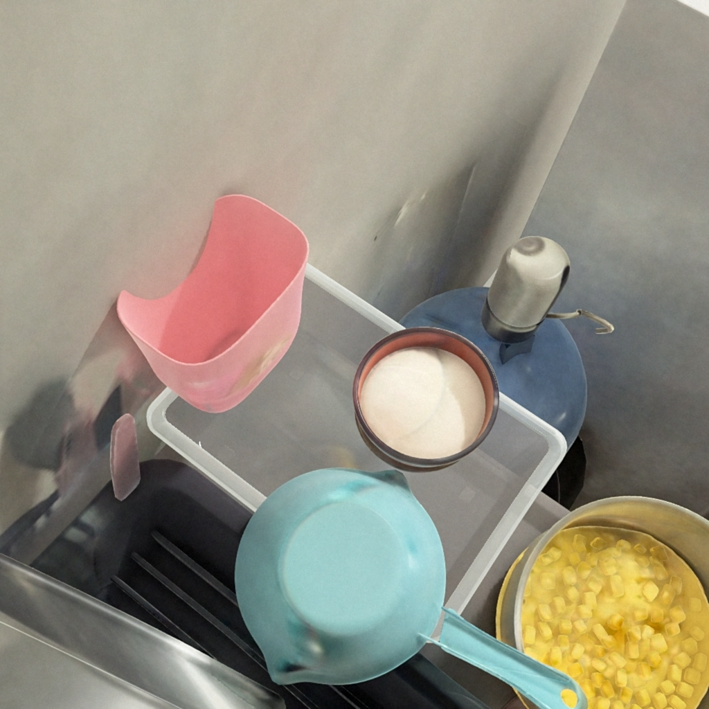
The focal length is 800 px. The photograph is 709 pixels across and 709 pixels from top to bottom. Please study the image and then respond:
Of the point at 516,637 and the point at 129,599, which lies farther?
the point at 129,599

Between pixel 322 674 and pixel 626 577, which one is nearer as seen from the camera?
pixel 322 674

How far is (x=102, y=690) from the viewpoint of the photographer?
0.482 m

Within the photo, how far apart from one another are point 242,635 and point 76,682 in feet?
0.793

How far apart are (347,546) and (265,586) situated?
0.209 ft

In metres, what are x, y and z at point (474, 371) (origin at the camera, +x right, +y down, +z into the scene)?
(0.102, 0.014, 0.677)

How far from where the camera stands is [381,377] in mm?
674

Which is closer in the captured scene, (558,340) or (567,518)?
(567,518)

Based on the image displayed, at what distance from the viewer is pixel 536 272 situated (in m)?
0.855

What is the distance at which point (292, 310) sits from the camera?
61.0 cm

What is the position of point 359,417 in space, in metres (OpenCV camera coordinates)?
(0.004, 0.050, 0.632)

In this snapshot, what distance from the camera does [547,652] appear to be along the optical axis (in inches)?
27.46

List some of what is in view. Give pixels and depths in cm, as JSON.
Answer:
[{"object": "reddish-brown bowl", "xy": [409, 382], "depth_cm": 67.3}, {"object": "light blue scoop", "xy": [338, 598], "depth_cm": 54.3}, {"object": "pink container", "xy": [202, 330], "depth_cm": 69.2}]

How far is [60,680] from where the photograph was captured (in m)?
0.475

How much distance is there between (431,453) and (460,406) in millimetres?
48

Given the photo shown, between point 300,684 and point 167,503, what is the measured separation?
0.638 ft

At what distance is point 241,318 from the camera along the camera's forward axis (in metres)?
0.716

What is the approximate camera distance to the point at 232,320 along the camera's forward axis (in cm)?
71.4
